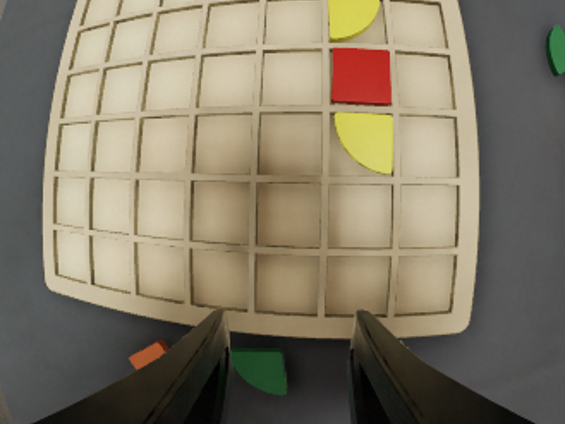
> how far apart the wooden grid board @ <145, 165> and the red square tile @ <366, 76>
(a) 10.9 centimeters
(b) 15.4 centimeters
a
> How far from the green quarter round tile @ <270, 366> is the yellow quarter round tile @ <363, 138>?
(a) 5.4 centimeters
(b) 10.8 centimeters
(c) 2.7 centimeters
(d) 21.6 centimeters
b
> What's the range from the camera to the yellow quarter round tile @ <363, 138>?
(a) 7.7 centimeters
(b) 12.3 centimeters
b
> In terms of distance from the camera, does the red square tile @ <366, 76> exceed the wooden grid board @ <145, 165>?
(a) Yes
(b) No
b
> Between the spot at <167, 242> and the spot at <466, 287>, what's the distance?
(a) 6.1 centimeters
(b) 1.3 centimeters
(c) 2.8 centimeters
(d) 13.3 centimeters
d
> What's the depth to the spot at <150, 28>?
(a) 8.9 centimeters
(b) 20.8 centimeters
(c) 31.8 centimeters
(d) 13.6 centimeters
d
